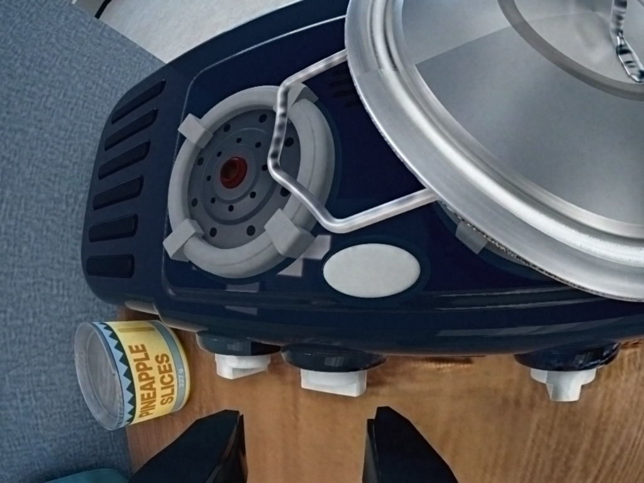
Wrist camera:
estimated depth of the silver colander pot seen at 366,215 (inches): 1.9
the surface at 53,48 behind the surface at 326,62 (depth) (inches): 3.7
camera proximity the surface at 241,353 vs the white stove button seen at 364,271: white stove button seen at 364,271
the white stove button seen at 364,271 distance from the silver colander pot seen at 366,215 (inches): 1.7
